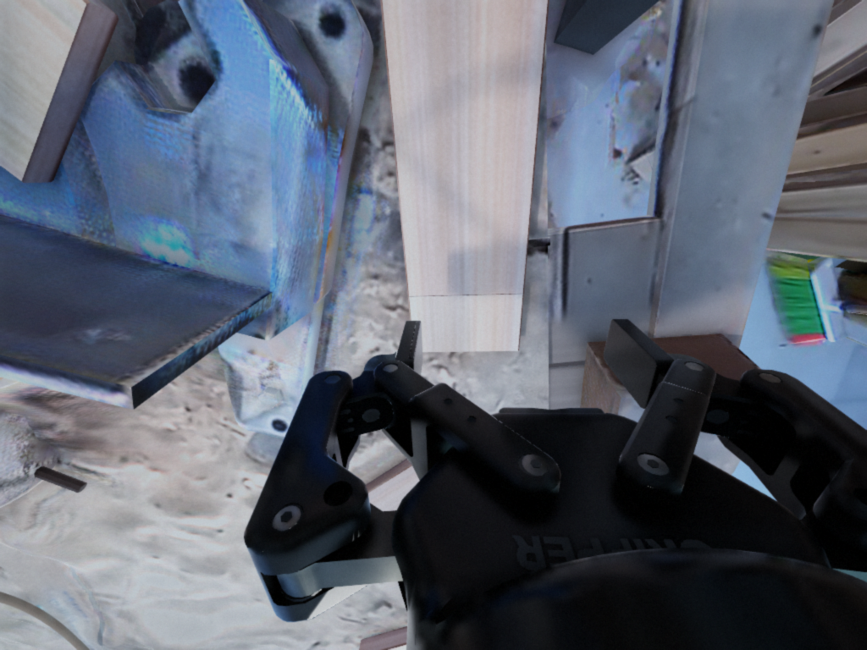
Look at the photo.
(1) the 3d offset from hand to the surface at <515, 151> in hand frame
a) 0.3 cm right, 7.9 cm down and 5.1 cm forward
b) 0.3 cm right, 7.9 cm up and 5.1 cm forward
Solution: b
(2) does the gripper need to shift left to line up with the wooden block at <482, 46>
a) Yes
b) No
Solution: a
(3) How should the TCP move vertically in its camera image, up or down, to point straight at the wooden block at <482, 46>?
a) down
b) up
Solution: b
